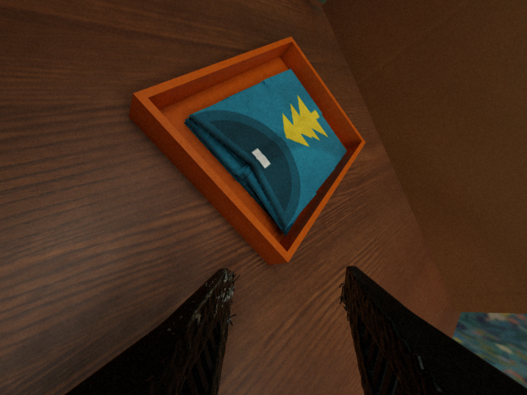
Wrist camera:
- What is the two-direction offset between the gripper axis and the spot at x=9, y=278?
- left 0.190 meters; down 0.049 meters
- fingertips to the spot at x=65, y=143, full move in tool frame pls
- left 0.187 meters; up 0.024 meters; forward 0.134 meters
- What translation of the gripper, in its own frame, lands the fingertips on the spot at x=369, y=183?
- right 0.165 meters; down 0.115 meters; forward 0.363 meters
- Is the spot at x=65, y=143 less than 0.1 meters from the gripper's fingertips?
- nope
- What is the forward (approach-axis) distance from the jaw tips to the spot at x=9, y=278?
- approx. 0.055 meters
